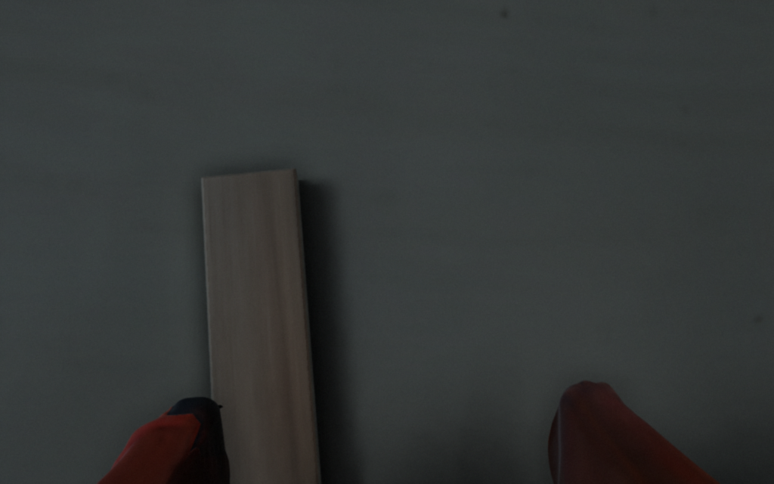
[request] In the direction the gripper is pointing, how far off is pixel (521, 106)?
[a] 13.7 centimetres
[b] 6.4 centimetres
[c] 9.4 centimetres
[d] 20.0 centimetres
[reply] [b] 6.4 centimetres
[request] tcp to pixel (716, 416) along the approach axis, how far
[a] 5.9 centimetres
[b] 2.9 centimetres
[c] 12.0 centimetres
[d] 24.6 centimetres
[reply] [b] 2.9 centimetres
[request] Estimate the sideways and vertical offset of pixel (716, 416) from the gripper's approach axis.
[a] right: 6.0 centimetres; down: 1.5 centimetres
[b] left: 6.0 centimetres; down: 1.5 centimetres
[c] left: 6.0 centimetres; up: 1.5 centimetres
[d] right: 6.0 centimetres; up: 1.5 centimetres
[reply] [a] right: 6.0 centimetres; down: 1.5 centimetres
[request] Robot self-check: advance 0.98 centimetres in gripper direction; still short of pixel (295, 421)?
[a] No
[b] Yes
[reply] [b] Yes
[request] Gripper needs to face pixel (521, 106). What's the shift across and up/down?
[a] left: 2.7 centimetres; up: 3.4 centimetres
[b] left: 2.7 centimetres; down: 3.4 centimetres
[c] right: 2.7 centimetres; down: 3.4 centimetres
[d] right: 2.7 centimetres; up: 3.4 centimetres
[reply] [d] right: 2.7 centimetres; up: 3.4 centimetres
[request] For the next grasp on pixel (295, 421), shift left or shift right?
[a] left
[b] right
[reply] [a] left
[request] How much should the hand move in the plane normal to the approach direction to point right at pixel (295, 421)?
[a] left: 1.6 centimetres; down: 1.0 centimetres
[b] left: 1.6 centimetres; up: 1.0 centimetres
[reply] [a] left: 1.6 centimetres; down: 1.0 centimetres
